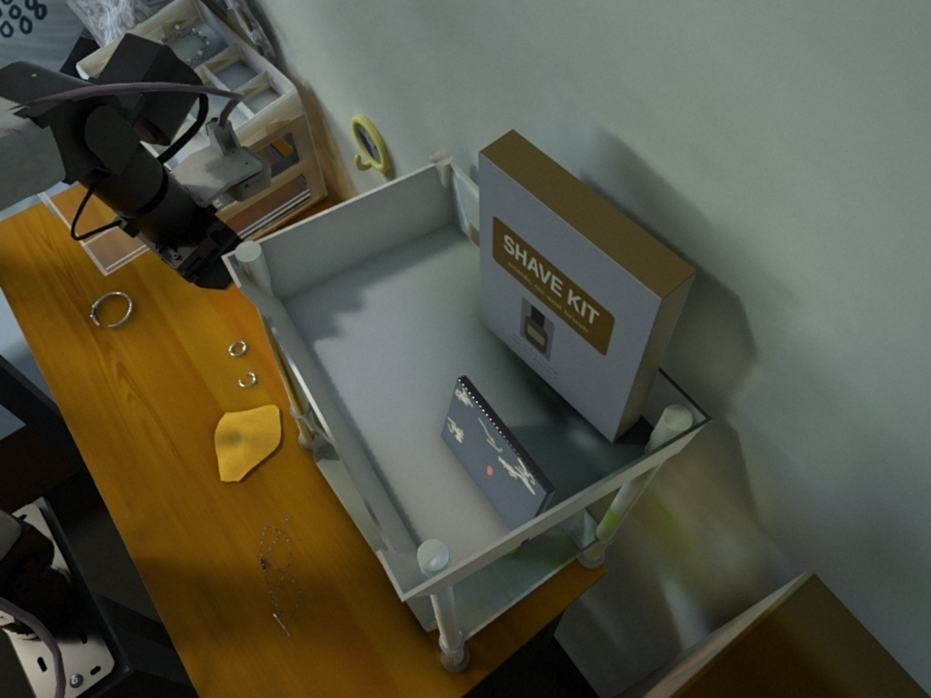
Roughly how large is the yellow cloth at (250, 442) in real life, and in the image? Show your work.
Real span ≈ 6.8 cm
Opposite edges: (215, 449), (279, 438)
Span in the image = √((279 − 215)² + (449 − 438)²) = 65 px
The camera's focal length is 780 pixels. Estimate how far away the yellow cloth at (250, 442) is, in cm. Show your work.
Distance = focal length × real span / span in the image = 780 × 6.8 / 65 = 81.6 cm
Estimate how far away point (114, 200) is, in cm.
62.8
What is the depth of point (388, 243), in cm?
62.2
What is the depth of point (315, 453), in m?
0.797
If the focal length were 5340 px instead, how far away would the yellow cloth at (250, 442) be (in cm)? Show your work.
Distance = focal length × real span / span in the image = 5340 × 6.8 / 65 = 558.6 cm
